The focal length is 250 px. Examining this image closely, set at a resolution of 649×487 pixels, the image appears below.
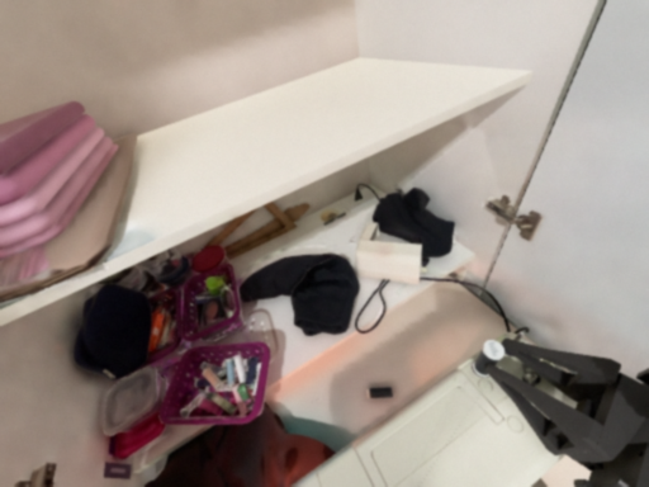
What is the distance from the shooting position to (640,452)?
0.176 meters

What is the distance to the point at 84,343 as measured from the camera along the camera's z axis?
0.473m

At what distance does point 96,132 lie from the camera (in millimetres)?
423

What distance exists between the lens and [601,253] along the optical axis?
1.253ft

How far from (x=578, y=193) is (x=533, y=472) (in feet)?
1.218

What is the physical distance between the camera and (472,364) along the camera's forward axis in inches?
11.55

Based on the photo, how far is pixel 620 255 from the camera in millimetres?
362

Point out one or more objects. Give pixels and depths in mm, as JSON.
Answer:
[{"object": "cream box", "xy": [401, 266], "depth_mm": 590}, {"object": "black garment", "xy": [332, 289], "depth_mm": 591}, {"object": "navy zip pouch", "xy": [112, 331], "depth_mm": 500}, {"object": "purple basket", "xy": [189, 357], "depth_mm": 521}, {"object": "flat brown package", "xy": [86, 235], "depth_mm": 248}]

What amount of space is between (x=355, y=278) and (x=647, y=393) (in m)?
0.474

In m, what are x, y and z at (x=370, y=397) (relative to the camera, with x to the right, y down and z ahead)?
(0.097, 0.323, 0.521)

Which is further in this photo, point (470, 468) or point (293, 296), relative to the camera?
point (293, 296)

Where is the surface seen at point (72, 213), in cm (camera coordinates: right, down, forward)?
(-29.1, -3.4, 28.7)

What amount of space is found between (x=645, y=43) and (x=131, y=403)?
88.3 cm

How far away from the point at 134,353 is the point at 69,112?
1.463ft

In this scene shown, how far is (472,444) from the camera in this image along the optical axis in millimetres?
246

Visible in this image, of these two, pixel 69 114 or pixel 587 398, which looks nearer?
pixel 587 398

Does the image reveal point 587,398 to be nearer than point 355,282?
Yes

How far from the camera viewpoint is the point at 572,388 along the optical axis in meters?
0.238
